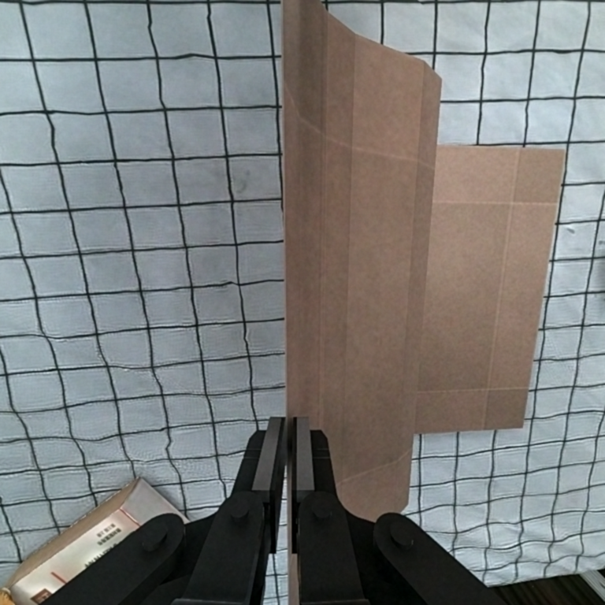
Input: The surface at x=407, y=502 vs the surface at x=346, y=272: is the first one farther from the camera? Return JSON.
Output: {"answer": true}
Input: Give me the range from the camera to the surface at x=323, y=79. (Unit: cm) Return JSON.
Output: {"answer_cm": 11.0}
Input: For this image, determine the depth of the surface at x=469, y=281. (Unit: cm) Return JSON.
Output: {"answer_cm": 25.0}
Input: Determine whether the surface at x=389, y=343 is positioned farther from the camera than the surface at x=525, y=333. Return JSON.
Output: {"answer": false}
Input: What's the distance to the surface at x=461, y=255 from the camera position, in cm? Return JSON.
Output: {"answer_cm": 24.5}
